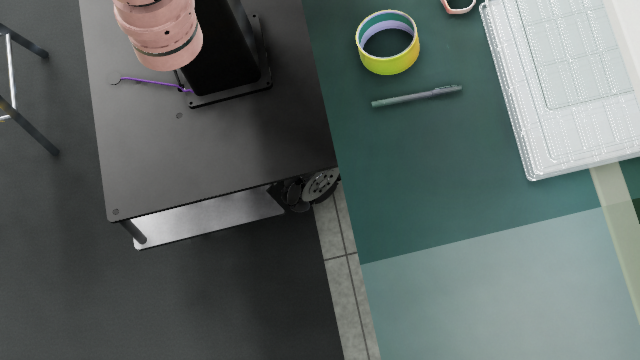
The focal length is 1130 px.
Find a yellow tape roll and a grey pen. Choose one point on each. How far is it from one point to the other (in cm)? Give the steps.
Yellow tape roll: at (409, 58), depth ≈ 170.7 cm
Grey pen: at (395, 99), depth ≈ 170.2 cm
Difference in the image plane ≈ 6.6 cm
Depth difference = 170.7 − 170.2 = 0.5 cm
Distance = √(difference in the image plane² + depth difference²) = √(6.6² + 0.5²) = 6.6 cm
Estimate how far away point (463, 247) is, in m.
1.61
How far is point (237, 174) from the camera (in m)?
2.19
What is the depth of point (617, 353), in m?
1.52
